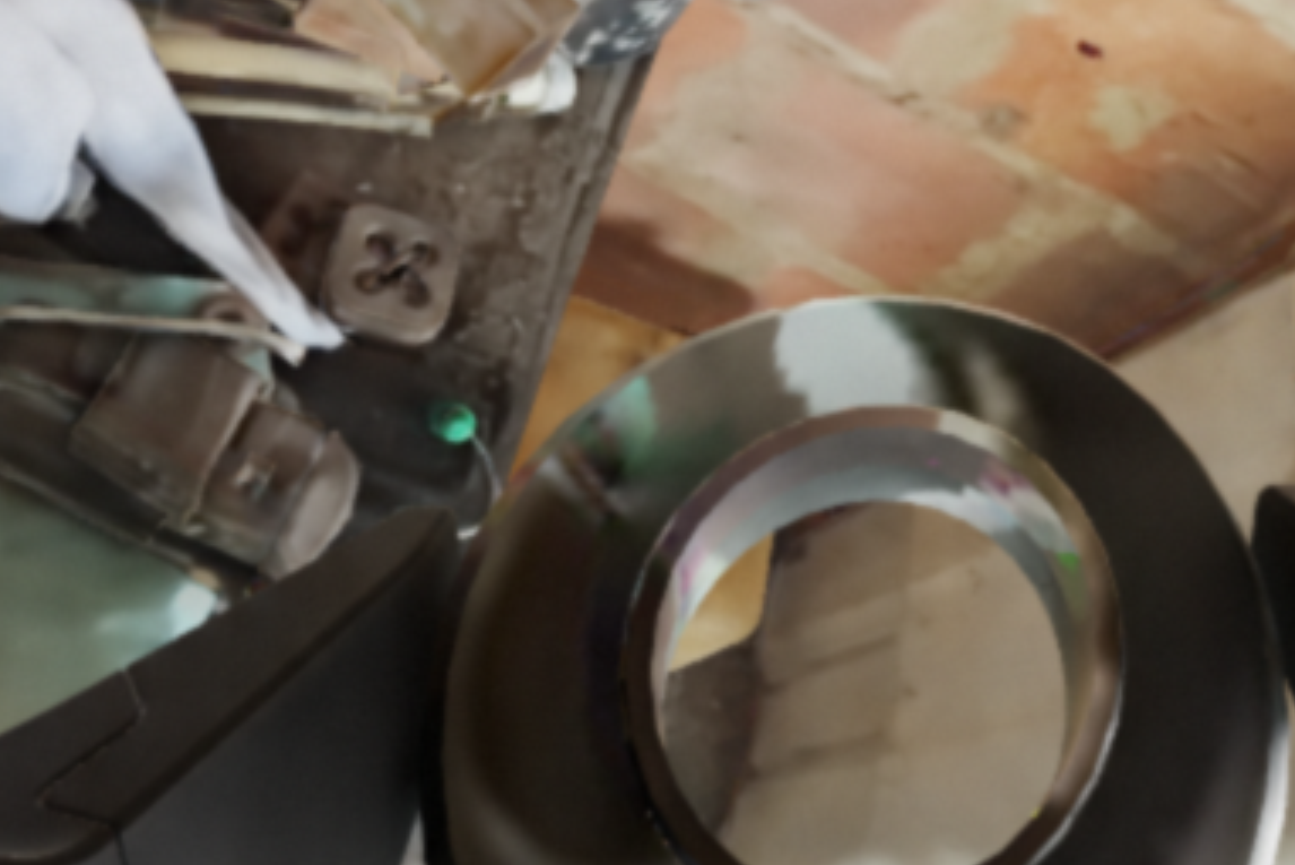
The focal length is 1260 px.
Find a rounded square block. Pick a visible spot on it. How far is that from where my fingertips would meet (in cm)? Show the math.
Where the fingertips would meet: pixel (830, 554), depth ≈ 11.2 cm
Rounded square block: pixel (391, 242), depth ≈ 48.2 cm
Forward = object depth - fingertip depth = 48.2 - 11.2 = 37.0 cm
Right of the fingertips ≈ -14.0 cm
Down from the fingertips ≈ -4.9 cm
Straight-line distance = sqrt(forward^2 + right^2 + down^2) = sqrt(37.0^2 + (-14.0)^2 + (-4.9)^2) = 39.9 cm
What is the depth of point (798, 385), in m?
0.111
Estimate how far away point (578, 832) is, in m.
0.091
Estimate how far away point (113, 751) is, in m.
0.067
